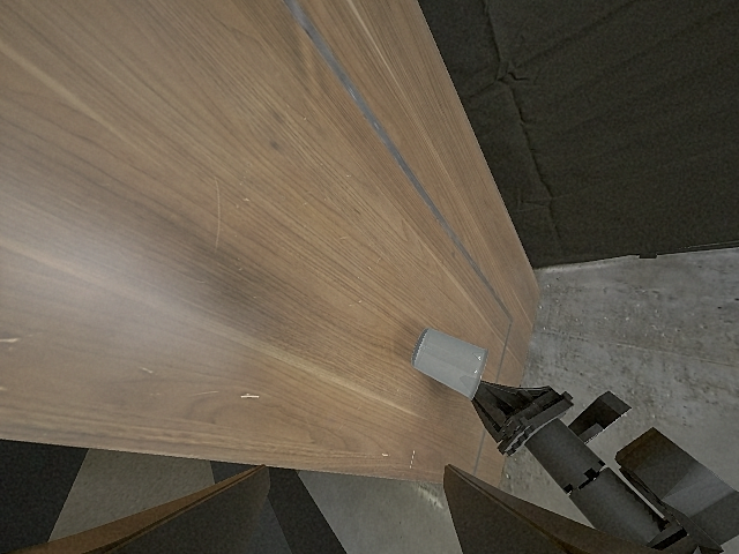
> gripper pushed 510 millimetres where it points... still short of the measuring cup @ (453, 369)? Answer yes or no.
no
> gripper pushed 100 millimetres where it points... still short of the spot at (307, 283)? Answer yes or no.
yes
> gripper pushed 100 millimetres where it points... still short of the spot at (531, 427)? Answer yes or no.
yes
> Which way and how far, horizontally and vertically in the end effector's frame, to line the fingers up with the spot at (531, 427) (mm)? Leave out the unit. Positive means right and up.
[+200, -139]
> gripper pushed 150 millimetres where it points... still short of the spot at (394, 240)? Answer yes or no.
yes
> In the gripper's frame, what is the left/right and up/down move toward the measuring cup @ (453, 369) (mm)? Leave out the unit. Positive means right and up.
[+120, -97]
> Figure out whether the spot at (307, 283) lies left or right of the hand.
left
